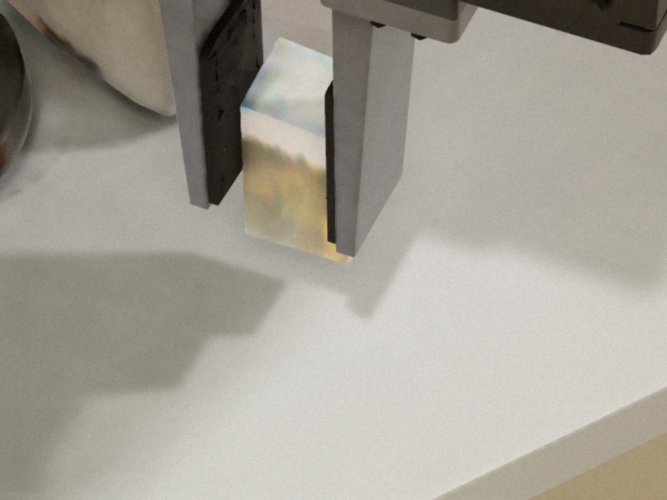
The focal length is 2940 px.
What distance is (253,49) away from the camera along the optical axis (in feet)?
1.925

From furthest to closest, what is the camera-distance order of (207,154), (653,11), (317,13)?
(317,13) → (207,154) → (653,11)

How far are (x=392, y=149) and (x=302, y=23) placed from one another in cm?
7.6

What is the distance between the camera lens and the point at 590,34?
1.647ft

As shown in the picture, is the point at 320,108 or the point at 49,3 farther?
the point at 49,3

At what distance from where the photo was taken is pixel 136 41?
651 mm

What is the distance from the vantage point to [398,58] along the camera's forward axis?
1.855 feet

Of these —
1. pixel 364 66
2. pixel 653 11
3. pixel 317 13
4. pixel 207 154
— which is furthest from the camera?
pixel 317 13

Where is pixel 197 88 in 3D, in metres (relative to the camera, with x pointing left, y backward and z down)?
(0.026, -0.571, -0.031)

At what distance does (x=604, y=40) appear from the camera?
1.645 ft

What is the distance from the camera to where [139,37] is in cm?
64.9

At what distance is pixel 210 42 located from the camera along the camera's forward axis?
0.566m

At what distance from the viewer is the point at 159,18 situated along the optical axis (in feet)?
2.088

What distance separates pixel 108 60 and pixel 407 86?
109 millimetres

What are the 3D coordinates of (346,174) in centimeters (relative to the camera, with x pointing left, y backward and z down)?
(-0.2, -57.1, -1.5)

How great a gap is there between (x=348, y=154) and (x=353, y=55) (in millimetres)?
28

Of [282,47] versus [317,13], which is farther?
[317,13]

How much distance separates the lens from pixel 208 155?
1.923 ft

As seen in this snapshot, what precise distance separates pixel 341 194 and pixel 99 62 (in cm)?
11.5

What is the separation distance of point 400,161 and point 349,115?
4.2 centimetres

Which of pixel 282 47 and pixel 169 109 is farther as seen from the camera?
pixel 169 109

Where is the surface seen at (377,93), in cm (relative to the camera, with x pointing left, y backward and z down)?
(-0.8, -55.9, -3.0)
